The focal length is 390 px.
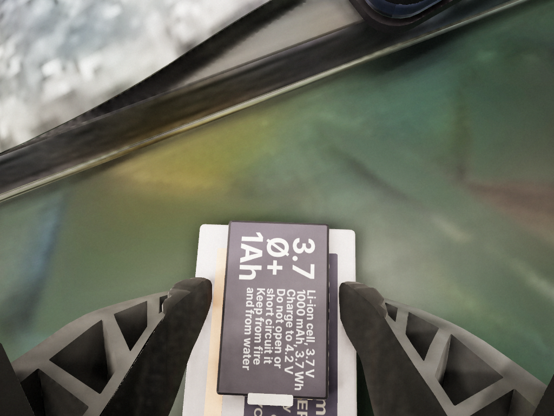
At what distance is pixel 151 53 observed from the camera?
109mm

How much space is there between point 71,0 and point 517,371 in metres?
0.135

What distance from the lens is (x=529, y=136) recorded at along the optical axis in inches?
5.77

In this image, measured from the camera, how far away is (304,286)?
119mm

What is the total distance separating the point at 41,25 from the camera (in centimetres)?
10.5

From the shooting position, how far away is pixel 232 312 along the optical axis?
117 millimetres

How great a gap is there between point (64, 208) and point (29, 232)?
0.047 feet

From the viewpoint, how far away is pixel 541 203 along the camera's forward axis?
0.459ft

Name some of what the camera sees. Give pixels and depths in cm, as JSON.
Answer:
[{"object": "phone battery", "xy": [272, 317], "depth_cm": 11.7}]

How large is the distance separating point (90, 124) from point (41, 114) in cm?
2.0

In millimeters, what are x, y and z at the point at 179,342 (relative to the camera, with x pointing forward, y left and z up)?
(94, 23, -32)

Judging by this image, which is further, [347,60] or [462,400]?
[347,60]

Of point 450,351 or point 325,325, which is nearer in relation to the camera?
point 450,351

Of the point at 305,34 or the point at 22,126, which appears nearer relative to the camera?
the point at 22,126

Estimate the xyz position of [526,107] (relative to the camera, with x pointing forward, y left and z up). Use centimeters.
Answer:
(15.0, -9.6, 3.9)

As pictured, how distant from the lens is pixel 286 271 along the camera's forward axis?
12.0 cm

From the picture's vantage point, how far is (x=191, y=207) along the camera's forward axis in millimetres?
141

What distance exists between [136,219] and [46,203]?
3.4cm
